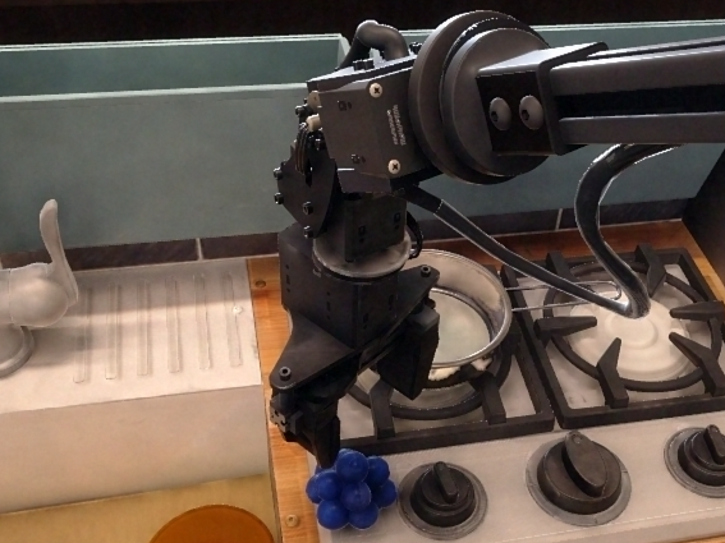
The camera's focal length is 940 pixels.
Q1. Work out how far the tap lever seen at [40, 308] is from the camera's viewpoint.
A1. 55.3cm.

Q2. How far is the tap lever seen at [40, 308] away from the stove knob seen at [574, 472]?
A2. 31.5cm.

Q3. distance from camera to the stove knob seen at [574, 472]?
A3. 49.6cm.

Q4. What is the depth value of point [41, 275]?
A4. 55.6cm.

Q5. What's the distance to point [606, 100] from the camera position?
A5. 23.4cm.

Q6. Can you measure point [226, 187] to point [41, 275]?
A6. 11.7cm.

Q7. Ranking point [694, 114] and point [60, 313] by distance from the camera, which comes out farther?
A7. Point [60, 313].

